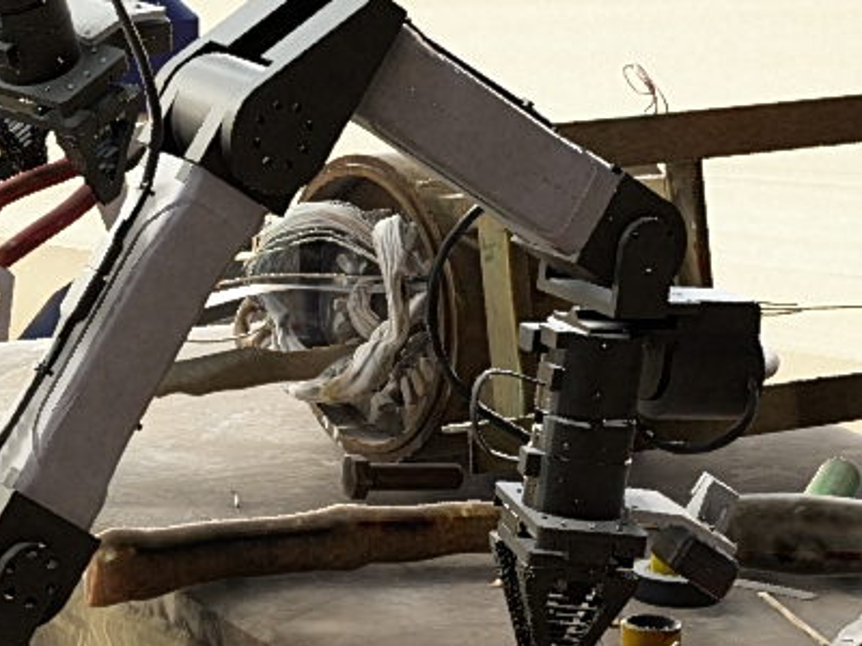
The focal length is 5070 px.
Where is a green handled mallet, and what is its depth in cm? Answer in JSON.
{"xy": [768, 524], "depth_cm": 312.9}
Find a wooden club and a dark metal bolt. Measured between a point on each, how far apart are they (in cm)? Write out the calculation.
Wooden club: pixel (121, 558), depth ≈ 302.5 cm
Dark metal bolt: pixel (386, 476), depth ≈ 327.8 cm
Offset in the image plane ≈ 16.8 cm
Depth offset = 327.8 - 302.5 = 25.3 cm
Distance = √(offset in the image plane² + depth offset²) = √(16.8² + 25.3²) = 30.4 cm
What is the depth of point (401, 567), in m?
3.130
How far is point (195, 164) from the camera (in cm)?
263.4
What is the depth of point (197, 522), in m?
3.202
